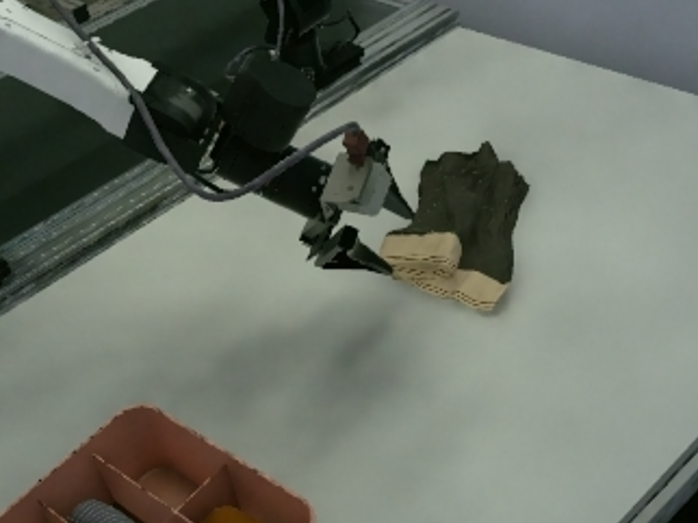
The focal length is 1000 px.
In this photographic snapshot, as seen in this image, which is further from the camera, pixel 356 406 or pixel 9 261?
pixel 9 261

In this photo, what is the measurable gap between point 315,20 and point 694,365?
2.364 feet

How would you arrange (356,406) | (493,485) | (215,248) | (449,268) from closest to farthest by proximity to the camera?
(493,485), (356,406), (449,268), (215,248)

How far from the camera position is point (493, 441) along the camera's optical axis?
0.91m

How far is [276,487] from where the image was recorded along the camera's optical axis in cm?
80.8

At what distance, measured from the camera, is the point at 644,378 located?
93.6 centimetres

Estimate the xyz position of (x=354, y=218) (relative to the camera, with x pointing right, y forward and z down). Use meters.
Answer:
(0.006, 1.205, -0.052)

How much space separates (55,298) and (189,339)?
0.20m

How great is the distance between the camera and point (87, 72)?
89.1 centimetres

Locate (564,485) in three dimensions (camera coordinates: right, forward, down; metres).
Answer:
(0.183, 0.860, 0.189)

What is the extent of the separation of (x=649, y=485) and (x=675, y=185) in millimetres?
425

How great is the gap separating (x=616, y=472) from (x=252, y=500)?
0.31 m

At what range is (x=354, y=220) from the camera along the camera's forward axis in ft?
3.94

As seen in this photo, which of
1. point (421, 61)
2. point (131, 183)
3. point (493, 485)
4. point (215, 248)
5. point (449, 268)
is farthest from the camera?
point (421, 61)

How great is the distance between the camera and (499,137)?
1285mm

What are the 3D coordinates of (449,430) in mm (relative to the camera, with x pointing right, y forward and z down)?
(92, 926, 155)

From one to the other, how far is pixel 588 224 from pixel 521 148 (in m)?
0.18

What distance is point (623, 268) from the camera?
1.06 m

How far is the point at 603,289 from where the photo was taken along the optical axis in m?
1.04

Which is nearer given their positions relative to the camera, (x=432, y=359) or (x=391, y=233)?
(x=432, y=359)

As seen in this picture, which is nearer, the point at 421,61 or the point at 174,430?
the point at 174,430

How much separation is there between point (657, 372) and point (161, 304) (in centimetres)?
54.0

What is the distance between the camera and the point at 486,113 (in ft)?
4.38
